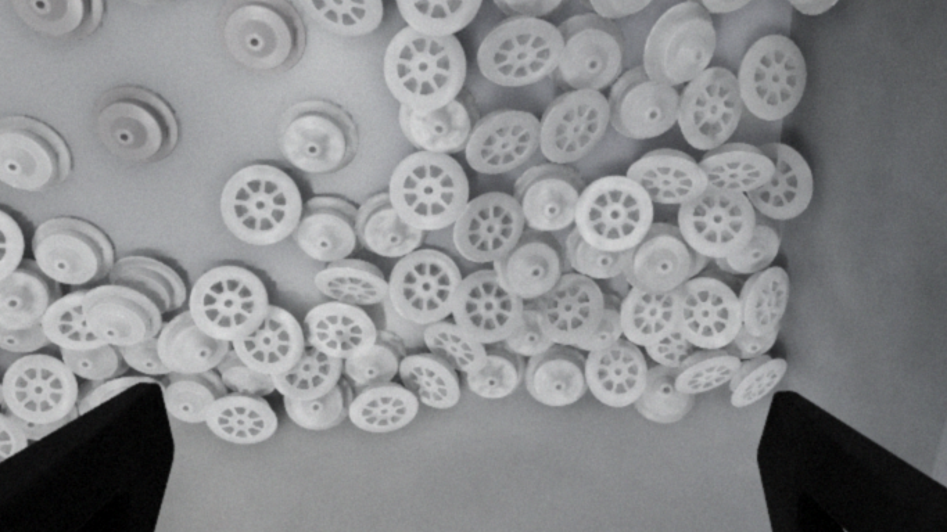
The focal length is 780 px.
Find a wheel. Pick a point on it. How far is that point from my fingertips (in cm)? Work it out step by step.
Where the fingertips would meet: at (475, 418), depth ≈ 11.7 cm
Wheel: at (777, 79), depth ≈ 26.3 cm
Ahead = object depth - fingertip depth = 26.3 - 11.7 = 14.6 cm
Right of the fingertips ≈ 9.3 cm
Down from the fingertips ≈ -8.0 cm
Straight-line distance = √(ahead² + right² + down²) = √(14.6² + 9.3² + (-8.0)²) = 19.1 cm
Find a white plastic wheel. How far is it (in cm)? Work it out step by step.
Pixel: (142, 114)
Opposite edges: (135, 86), (135, 161)
Size in pixels = 161 - 86 = 75 px
Real size ≈ 2.6 cm
Distance from the camera = focal length · real size / size in pixels = 780 · 2.6 / 75 = 27.0 cm
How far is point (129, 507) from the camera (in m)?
0.101
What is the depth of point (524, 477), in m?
0.327
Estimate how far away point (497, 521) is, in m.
0.319
